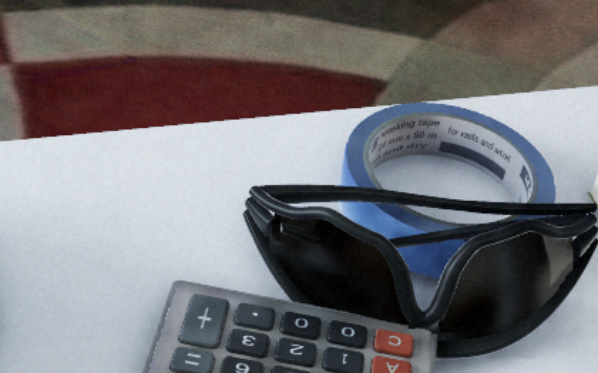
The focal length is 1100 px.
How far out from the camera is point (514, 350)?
1.430ft

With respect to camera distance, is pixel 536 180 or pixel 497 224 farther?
pixel 536 180

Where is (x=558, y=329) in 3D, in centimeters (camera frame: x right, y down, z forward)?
(10.6, 5.9, 44.8)

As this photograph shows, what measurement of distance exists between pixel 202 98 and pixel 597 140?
0.700 metres

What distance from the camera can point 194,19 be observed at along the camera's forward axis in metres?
1.318

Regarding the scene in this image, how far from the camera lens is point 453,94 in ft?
4.167

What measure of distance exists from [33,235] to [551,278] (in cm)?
20.9

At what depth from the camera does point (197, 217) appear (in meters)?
0.471

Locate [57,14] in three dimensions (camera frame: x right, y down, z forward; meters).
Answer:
(-0.281, -0.200, 1.287)

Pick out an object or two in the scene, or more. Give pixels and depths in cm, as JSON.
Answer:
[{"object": "blue masking tape", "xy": [466, 138], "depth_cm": 51.4}]

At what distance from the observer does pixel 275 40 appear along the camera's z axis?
130.7cm

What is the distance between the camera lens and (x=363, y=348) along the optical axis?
16.16 inches

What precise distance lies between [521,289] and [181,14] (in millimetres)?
957

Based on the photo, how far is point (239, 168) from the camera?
1.637 ft

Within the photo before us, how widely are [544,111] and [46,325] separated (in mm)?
284

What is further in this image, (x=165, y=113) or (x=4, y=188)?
(x=165, y=113)

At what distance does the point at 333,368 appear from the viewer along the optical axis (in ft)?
1.306
